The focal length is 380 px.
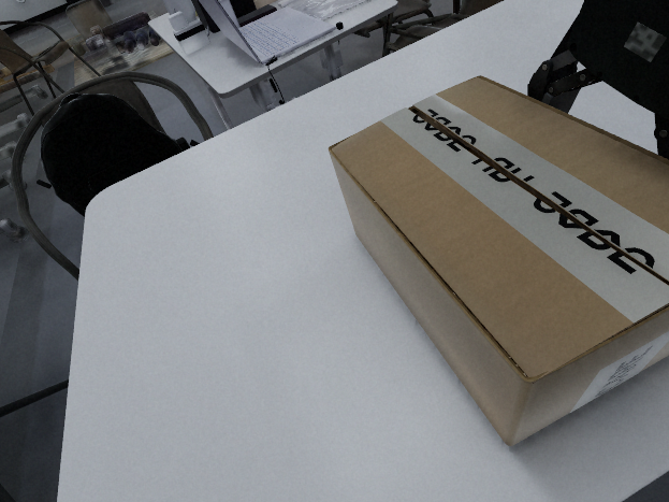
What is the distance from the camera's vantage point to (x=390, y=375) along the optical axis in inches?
10.63

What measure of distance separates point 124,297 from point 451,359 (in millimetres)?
338

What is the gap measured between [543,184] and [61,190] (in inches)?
49.37

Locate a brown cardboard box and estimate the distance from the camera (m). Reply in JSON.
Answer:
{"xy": [470, 188], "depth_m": 0.223}

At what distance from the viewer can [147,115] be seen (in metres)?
1.264

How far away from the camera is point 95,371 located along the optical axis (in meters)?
0.343

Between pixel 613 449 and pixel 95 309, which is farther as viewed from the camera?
pixel 95 309

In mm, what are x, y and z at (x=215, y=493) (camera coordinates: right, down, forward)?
(-78, 160, 248)

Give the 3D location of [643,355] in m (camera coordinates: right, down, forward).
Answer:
(0.158, 0.053, 0.193)

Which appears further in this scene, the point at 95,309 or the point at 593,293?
the point at 95,309

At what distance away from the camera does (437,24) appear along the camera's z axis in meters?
1.667

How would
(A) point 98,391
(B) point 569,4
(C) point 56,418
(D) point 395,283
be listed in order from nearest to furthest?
(D) point 395,283
(A) point 98,391
(B) point 569,4
(C) point 56,418

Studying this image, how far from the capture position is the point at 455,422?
0.239m

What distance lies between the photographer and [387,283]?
32.4 cm

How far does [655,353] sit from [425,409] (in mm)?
132

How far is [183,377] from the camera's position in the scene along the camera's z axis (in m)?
0.314

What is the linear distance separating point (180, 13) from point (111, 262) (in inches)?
43.68

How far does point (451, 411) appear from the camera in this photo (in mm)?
244

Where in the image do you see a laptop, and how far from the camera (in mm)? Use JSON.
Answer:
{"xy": [268, 40], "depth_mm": 1124}
